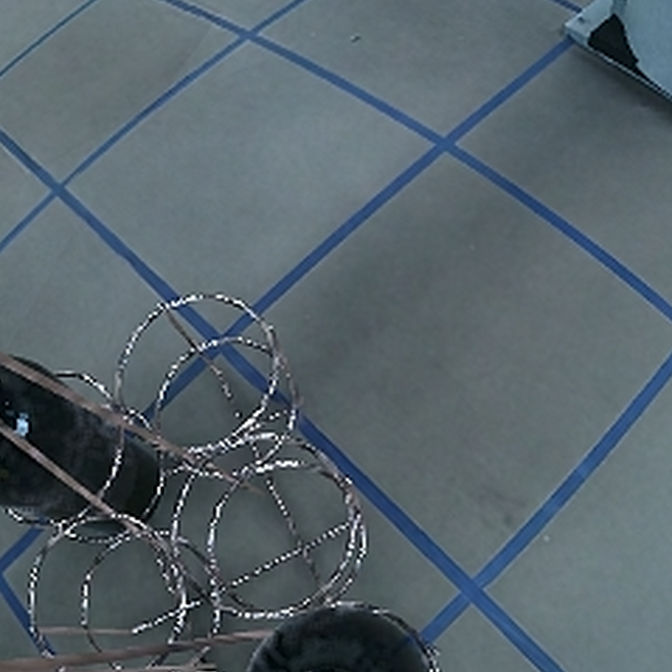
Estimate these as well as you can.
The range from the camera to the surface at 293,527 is 38.5 centimetres.
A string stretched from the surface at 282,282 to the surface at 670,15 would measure 38.0 centimetres.
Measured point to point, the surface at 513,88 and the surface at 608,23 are 11.7 centimetres apart.
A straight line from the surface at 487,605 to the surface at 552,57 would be 46.4 centimetres long.
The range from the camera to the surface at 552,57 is 53.4 centimetres.
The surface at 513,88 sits 52.1 centimetres from the camera.
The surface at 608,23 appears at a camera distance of 50.5 centimetres.
